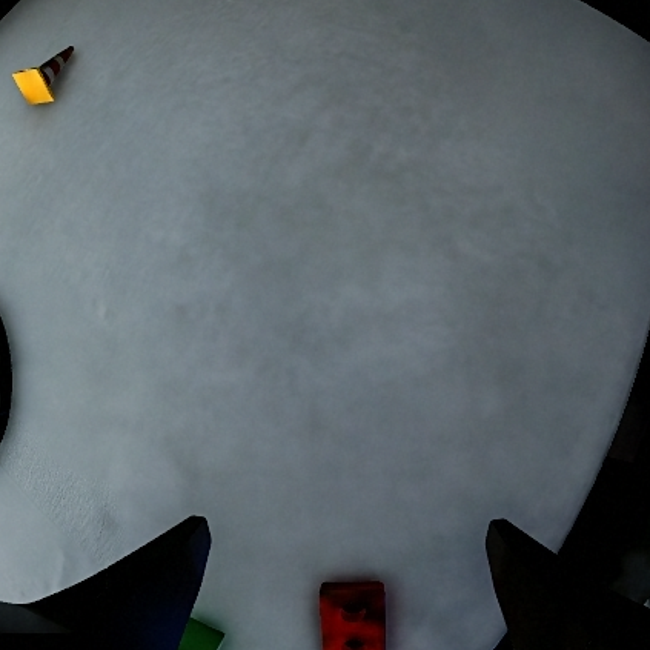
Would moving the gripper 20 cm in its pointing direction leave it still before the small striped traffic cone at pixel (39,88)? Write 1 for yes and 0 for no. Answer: 0
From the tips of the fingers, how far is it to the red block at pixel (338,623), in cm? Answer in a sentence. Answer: The red block at pixel (338,623) lies roughly 7 cm from the fingertips.
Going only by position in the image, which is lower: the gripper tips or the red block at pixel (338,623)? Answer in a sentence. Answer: The red block at pixel (338,623) is lower in the image.
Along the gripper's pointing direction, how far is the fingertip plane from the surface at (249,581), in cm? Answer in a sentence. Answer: The fingertips would draw level with the surface at (249,581) after a forward move of 3 cm.
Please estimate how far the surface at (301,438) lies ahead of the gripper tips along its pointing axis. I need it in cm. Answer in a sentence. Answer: The forward distance from the fingertips along the gripper's pointing direction to the surface at (301,438) is 5 cm.
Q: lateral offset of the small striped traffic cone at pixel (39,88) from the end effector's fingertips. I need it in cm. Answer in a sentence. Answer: Relative to the jaws, the side-to-side position of the small striped traffic cone at pixel (39,88) is 20 cm left.
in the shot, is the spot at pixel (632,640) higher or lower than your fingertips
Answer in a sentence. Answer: The spot at pixel (632,640) is lower in the shot.
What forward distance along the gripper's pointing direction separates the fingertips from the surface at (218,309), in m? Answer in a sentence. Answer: Ignoring sideways offset, the surface at (218,309) is ahead of the fingertips along the tool axis by 0.07 m.
